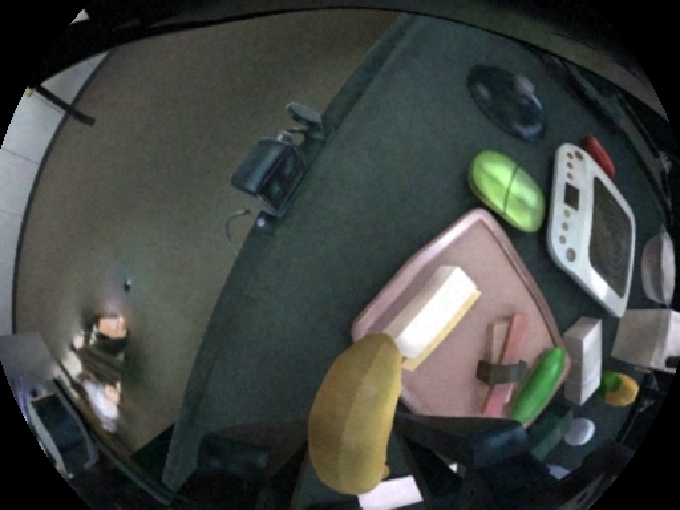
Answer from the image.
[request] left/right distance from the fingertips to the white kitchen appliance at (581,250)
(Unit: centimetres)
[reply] 21.9 right
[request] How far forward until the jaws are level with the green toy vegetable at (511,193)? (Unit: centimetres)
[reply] 5.3
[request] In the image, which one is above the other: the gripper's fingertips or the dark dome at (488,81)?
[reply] the dark dome at (488,81)
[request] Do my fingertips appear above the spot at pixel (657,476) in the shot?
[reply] yes
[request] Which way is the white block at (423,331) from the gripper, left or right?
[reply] right
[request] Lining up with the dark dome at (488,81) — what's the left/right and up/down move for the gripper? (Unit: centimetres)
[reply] 15.6 right, 28.0 up
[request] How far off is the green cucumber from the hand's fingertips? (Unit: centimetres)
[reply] 17.5
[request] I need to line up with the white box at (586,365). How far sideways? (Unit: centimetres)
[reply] 25.1 right
